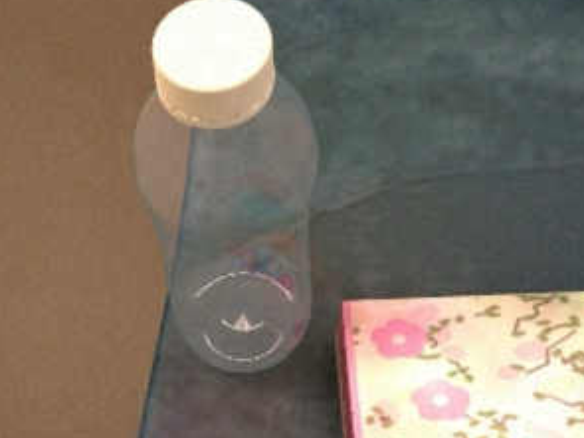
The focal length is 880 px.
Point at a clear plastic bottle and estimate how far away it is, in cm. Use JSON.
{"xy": [246, 195], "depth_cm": 23.6}
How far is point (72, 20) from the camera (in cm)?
142.5
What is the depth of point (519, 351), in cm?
30.7
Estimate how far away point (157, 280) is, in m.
1.202
